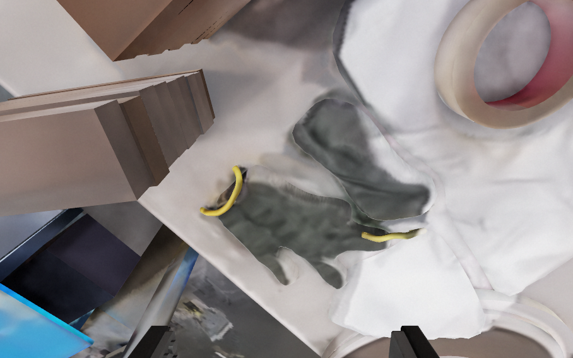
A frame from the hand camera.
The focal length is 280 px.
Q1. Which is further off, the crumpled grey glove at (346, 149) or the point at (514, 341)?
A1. point at (514, 341)

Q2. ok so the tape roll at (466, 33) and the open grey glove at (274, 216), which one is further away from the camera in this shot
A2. open grey glove

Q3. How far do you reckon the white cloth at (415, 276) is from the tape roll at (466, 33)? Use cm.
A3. 28.2

